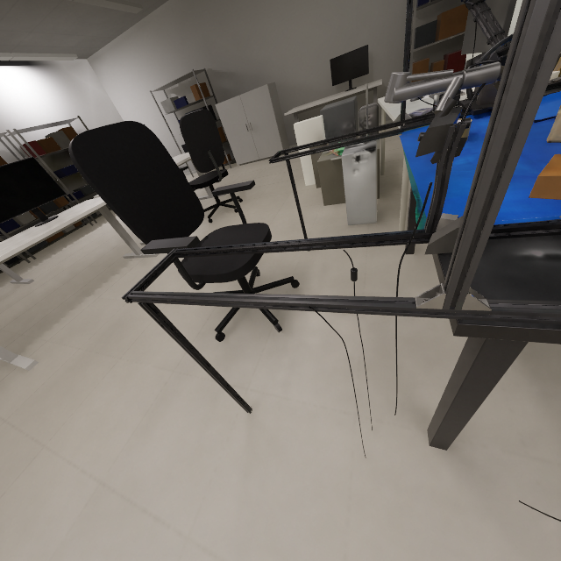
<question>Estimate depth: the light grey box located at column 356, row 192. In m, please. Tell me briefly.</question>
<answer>About 1.7 meters.</answer>
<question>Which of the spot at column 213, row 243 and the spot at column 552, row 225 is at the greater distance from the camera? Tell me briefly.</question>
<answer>I'd go with the spot at column 213, row 243.</answer>
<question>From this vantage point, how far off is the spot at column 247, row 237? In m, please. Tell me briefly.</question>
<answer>Estimated at 1.2 meters.</answer>
